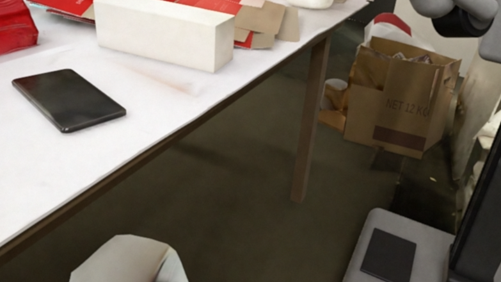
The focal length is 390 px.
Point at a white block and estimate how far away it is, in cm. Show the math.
Pixel: (128, 28)
Edges: (95, 18), (233, 46)
Span in pixels = sqrt((233 - 95)^2 + (46 - 18)^2) = 141 px
Actual span: about 24.1 cm
Depth = focal length * actual span / span in pixels = 390 * 24.1 / 141 = 66.7 cm
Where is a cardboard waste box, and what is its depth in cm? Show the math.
Pixel: (408, 118)
Edges: (386, 150), (413, 45)
Span in pixels = sqrt((413 - 386)^2 + (150 - 45)^2) = 108 px
Actual span: about 61.6 cm
Depth = focal length * actual span / span in pixels = 390 * 61.6 / 108 = 222.4 cm
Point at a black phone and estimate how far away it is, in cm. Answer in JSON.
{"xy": [79, 104], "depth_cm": 50.0}
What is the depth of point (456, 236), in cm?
117.2
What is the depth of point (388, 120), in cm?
210.5
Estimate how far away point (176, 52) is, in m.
0.658
